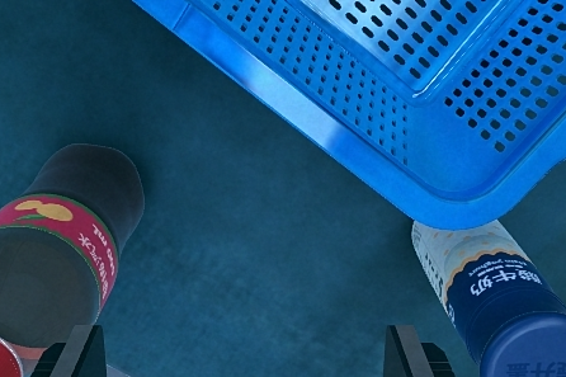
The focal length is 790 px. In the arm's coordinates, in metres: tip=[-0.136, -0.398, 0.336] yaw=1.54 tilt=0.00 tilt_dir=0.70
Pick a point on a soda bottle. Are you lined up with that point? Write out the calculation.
Soda bottle: pixel (93, 198)
Going straight down, the gripper lands at: (252, 134)
Gap right in the image: about -0.076 m
Gap up in the image: about -0.008 m
Image right, in the arm's axes = (cos(yaw), sin(yaw)) = (cos(1.54), sin(1.54)) = (0.031, 1.000)
Image up, in the arm's axes = (-sin(yaw), cos(yaw)) = (-1.000, 0.031)
Move = gap right * image right + gap up * image up = -0.076 * (0.031, 1.000) + (-0.008) * (-1.000, 0.031) = (0.006, -0.076) m
New position = tip + move = (-0.136, -0.398) + (0.006, -0.076) = (-0.130, -0.474) m
Length of the move = sqrt(0.006^2 + (-0.076)^2) = 0.076 m
Lined up (within 0.02 m)? 0.076 >= 0.02, so no
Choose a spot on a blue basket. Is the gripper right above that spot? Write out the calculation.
Blue basket: pixel (438, 158)
Going straight down, the gripper lands at: (252, 134)
Gap right in the image: about 0.096 m
Gap up in the image: about 0.003 m
Image right, in the arm's axes = (cos(yaw), sin(yaw)) = (cos(1.54), sin(1.54)) = (0.031, 1.000)
Image up, in the arm's axes = (-sin(yaw), cos(yaw)) = (-1.000, 0.031)
Move = gap right * image right + gap up * image up = 0.096 * (0.031, 1.000) + 0.003 * (-1.000, 0.031) = (0.000, 0.096) m
New position = tip + move = (-0.136, -0.398) + (0.000, 0.096) = (-0.136, -0.302) m
Length of the move = sqrt(0.000^2 + 0.096^2) = 0.096 m
Lined up (within 0.02 m)? 0.096 >= 0.02, so no
